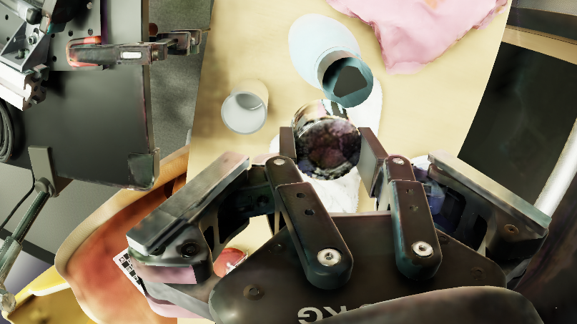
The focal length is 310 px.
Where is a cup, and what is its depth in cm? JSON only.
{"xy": [251, 106], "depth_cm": 46.7}
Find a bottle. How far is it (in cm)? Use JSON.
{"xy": [319, 60], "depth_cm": 21.0}
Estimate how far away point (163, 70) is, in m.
1.214
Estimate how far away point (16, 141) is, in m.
0.318
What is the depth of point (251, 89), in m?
0.397
